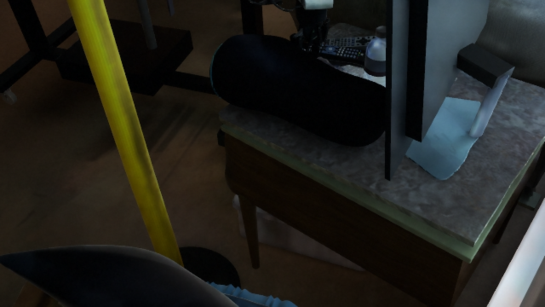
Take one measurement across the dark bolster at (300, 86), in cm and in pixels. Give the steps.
Actual span ~ 15.2 cm
Opposite edges: (288, 121), (312, 55)
Apparent span = sqrt((312 - 288)**2 + (121 - 55)**2) = 70 px
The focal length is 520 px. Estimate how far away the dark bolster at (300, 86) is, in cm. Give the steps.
Distance = focal length * actual span / apparent span = 520 * 15.2 / 70 = 112.9 cm
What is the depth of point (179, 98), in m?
2.242
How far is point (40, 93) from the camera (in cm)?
232.6
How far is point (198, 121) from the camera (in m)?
2.119
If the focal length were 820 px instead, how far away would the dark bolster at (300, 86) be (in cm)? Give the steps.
Distance = focal length * actual span / apparent span = 820 * 15.2 / 70 = 178.1 cm
